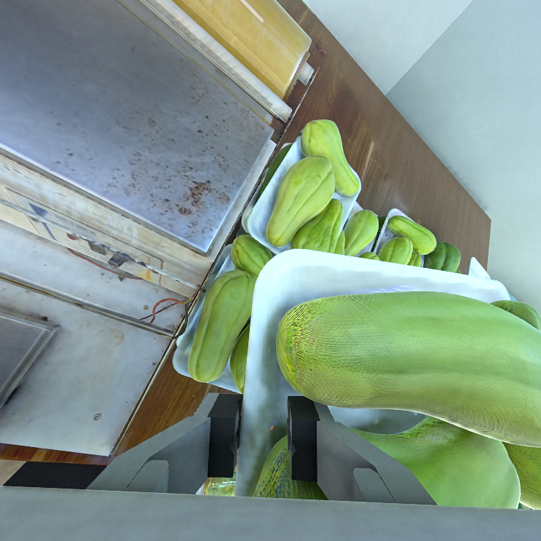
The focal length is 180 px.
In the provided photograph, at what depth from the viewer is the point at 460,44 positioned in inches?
19.69

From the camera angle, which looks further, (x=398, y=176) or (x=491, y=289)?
(x=398, y=176)

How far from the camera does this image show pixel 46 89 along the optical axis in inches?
5.79

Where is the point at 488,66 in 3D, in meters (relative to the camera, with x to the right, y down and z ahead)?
(0.620, -0.578, 0.516)

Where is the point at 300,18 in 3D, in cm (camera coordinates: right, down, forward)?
(8.1, -68.1, 48.9)

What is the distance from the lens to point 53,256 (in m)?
0.244

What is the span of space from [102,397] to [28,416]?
2.85 inches

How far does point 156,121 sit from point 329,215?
22.7 cm

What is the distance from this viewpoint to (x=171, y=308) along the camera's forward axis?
0.291 m

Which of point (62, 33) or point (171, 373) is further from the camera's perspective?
point (171, 373)

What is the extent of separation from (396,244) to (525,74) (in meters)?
0.689

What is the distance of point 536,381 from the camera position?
0.203ft

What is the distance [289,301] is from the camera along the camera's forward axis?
0.088 metres

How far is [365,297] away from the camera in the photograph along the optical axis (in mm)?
74

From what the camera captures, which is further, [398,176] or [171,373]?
[398,176]

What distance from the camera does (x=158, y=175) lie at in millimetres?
171

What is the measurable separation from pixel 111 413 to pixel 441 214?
105.0 centimetres
